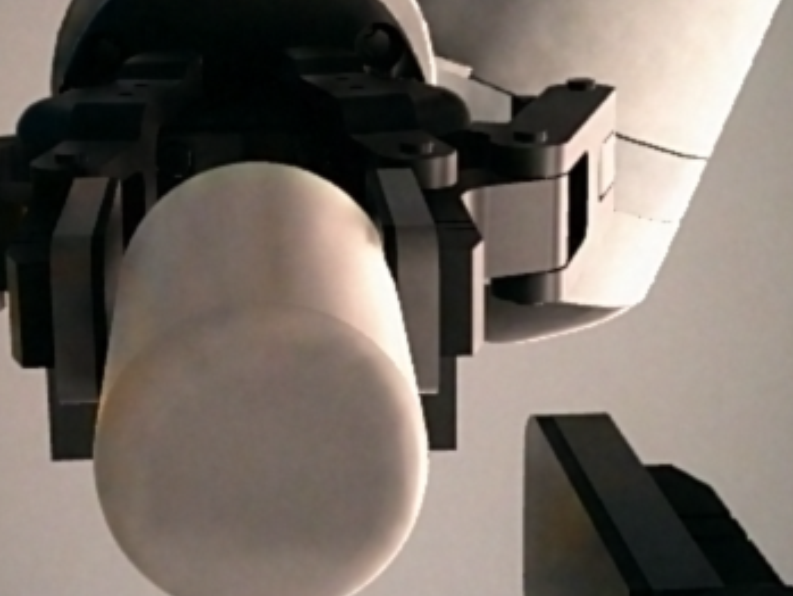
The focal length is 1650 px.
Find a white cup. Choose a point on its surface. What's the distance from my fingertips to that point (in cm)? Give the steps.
Where the fingertips would meet: pixel (253, 539), depth ≈ 14.8 cm
White cup: pixel (235, 292), depth ≈ 16.6 cm
Ahead = object depth - fingertip depth = 16.6 - 14.8 = 1.8 cm
Right of the fingertips ≈ -0.2 cm
Down from the fingertips ≈ -2.1 cm
Straight-line distance = sqrt(ahead^2 + right^2 + down^2) = sqrt(1.8^2 + (-0.2)^2 + (-2.1)^2) = 2.8 cm
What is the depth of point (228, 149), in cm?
27.4
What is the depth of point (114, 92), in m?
0.276
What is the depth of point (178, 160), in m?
0.275
